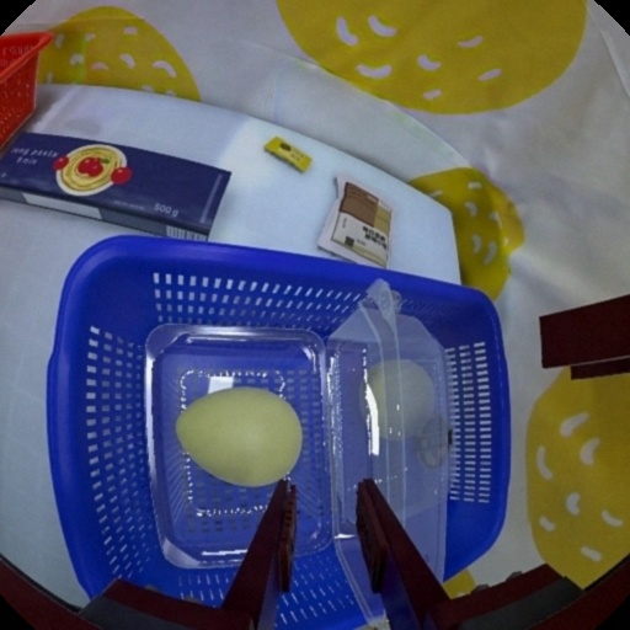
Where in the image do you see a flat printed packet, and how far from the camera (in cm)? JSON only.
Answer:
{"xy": [348, 231], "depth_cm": 31.4}

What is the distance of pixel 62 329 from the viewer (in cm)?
10.3

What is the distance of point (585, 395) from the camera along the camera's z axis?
199 mm

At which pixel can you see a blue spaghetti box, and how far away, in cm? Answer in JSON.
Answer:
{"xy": [111, 187], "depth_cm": 19.5}

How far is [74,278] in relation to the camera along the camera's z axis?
111 mm

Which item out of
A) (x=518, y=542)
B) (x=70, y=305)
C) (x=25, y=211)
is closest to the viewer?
(x=70, y=305)

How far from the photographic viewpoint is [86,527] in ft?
0.274

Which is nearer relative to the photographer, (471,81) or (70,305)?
(70,305)

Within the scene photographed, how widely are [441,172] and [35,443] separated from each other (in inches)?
23.60

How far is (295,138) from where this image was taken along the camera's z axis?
343 mm

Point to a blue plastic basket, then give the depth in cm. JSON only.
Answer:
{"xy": [111, 281], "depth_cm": 13.2}

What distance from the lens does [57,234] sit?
0.631 ft

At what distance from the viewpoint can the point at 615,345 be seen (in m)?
0.064

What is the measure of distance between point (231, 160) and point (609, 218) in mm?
433

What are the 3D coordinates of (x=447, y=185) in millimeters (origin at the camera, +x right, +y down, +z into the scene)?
(219, -215, 413)

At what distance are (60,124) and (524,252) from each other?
62.1 cm

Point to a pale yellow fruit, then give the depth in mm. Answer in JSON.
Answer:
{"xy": [238, 443], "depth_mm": 160}

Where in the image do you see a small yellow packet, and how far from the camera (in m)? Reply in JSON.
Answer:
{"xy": [284, 153], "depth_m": 0.313}

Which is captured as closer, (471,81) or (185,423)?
(185,423)

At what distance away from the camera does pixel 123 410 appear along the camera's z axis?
0.154 m

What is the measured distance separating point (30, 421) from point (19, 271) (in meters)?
0.137

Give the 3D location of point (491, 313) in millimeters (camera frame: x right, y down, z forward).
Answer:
(173, -2, 248)
